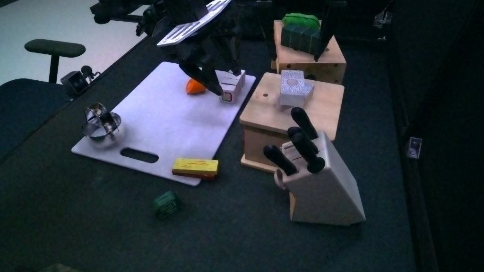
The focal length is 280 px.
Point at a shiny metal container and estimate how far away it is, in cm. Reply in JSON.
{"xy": [108, 122], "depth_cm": 52.6}
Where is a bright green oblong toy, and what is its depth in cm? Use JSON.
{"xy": [298, 15], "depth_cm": 63.0}
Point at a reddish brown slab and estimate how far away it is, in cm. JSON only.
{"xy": [208, 176], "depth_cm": 48.3}
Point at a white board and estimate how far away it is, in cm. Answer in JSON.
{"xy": [165, 123], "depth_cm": 59.9}
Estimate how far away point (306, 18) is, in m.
0.626
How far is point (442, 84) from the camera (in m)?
0.434
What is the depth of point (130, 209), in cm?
45.7
